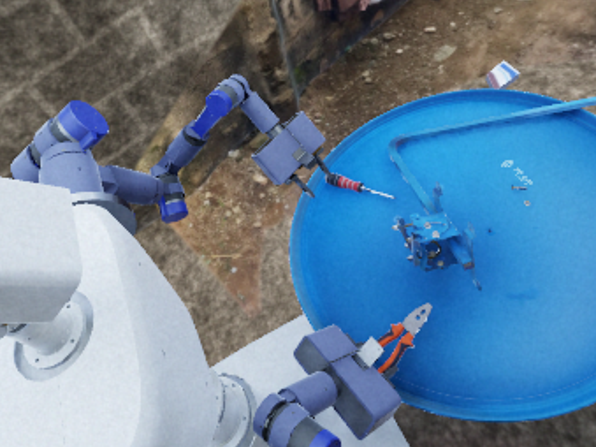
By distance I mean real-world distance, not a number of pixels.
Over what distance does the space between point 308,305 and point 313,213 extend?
0.223 meters

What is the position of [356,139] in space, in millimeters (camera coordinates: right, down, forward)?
(154, -222, 1210)

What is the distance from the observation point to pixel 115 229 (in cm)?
57.5

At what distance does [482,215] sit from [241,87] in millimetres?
565

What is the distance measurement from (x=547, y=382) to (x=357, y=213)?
17.46 inches

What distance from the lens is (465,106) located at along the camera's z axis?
3.852 ft

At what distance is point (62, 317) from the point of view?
504 mm

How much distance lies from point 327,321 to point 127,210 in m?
0.489

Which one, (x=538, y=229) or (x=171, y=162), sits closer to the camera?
(x=538, y=229)

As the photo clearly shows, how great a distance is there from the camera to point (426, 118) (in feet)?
3.872

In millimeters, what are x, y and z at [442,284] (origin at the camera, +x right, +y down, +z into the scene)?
(275, 107, 958)

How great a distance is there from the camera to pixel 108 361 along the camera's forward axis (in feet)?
1.614

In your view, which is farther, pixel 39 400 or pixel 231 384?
pixel 231 384

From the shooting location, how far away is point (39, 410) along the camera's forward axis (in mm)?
482

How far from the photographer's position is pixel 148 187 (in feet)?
3.380

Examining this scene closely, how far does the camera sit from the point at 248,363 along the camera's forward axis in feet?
5.147

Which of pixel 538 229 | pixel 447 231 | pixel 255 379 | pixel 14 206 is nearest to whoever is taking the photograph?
pixel 14 206
